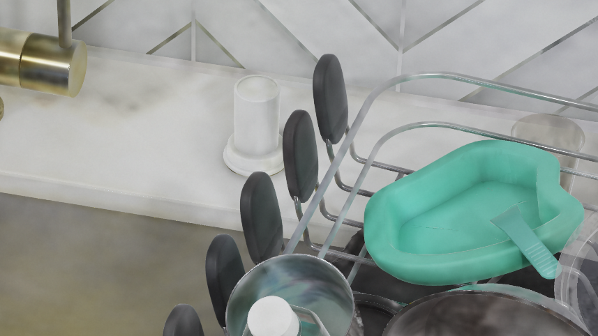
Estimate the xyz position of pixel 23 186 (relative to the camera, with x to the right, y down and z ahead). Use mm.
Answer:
(-187, 13, 1479)

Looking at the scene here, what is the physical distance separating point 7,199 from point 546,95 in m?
0.389

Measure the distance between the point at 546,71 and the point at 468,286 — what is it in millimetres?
385

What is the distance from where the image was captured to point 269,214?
1.267m

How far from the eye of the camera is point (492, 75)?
1523mm

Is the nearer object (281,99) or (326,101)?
(326,101)

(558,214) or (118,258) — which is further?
(118,258)

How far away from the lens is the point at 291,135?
1286mm

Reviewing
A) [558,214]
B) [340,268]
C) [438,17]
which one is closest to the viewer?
[558,214]

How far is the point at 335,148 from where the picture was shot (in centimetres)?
150.5

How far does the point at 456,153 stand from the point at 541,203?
0.310ft

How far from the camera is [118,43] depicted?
62.04 inches

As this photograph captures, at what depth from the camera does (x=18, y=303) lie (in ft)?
5.077

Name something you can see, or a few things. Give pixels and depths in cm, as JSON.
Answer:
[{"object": "white cylinder", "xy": [257, 114], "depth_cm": 145.1}, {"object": "metal dish rack", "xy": [261, 230], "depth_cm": 125.7}, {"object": "green container", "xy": [474, 218], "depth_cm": 133.1}, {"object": "faucet handle", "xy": [61, 73], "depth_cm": 145.8}]

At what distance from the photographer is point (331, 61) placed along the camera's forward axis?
1341 mm

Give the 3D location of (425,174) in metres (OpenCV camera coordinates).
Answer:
(0.079, 0.004, 1.354)

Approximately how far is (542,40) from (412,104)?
0.109m

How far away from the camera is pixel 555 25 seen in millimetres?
1486
